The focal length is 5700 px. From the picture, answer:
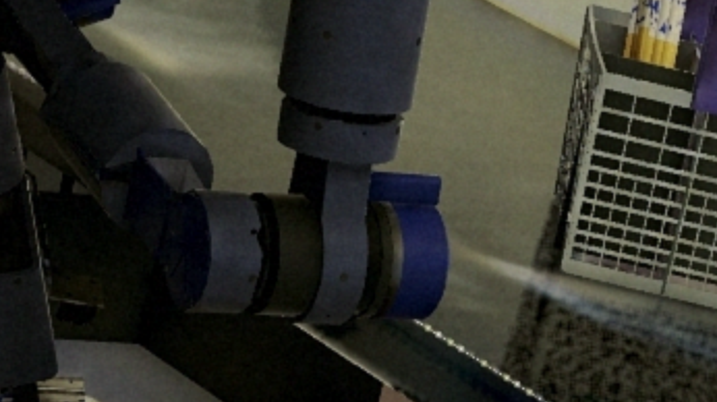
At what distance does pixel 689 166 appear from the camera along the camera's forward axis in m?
3.407

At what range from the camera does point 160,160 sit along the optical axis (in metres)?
3.093

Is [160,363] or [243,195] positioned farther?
[160,363]

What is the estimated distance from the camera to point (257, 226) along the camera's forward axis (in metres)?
3.019

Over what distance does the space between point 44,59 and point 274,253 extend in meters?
0.294

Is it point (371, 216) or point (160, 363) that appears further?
point (160, 363)

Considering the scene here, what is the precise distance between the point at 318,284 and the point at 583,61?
0.542m

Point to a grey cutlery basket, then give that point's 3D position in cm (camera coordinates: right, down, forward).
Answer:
[628, 179], at (16.4, -1.3, 345.2)

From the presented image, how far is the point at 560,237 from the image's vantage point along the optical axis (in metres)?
3.463

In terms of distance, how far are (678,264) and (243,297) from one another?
0.507m

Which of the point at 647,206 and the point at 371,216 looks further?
the point at 647,206

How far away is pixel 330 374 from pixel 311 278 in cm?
63.0

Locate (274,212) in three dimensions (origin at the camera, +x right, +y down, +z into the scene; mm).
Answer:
(-45, 6, 3029)

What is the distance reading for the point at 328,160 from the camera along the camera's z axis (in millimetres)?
3026

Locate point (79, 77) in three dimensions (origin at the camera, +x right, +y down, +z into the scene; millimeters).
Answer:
(-155, -68, 3168)

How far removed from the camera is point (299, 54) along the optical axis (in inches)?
118.57

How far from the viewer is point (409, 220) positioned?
3.059 metres

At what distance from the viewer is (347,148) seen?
3.016m
